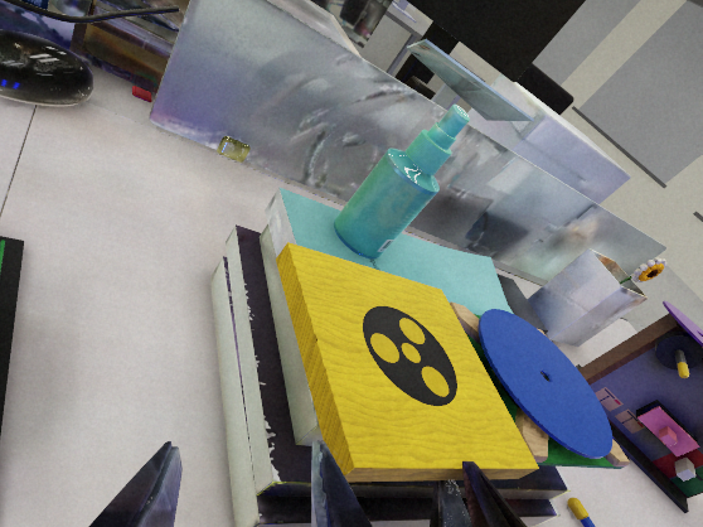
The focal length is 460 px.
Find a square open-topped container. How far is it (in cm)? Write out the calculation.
Pixel: (577, 305)
Edges: (559, 271), (606, 327)
Size in the image = sqrt((606 - 559)**2 + (327 - 271)**2) = 73 px
Actual size ~ 11.9 cm
Depth = focal length * actual size / size in the image = 460 * 11.9 / 73 = 75.0 cm
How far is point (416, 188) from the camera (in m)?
0.31
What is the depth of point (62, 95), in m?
0.43
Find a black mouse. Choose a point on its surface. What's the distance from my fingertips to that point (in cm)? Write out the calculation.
Where the fingertips would meet: pixel (236, 453), depth ~ 10.9 cm
Black mouse: pixel (29, 58), depth ~ 39.4 cm
Ahead = object depth - fingertip depth = 39.4 - 10.9 = 28.5 cm
Right of the fingertips ~ -21.5 cm
Down from the fingertips ~ -24.4 cm
Straight-line distance = sqrt(ahead**2 + right**2 + down**2) = sqrt(28.5**2 + (-21.5)**2 + (-24.4)**2) = 43.2 cm
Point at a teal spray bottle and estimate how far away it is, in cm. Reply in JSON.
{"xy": [365, 236], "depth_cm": 34.2}
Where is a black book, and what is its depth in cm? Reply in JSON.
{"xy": [252, 322], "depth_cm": 31.5}
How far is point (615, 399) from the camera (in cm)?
61.4
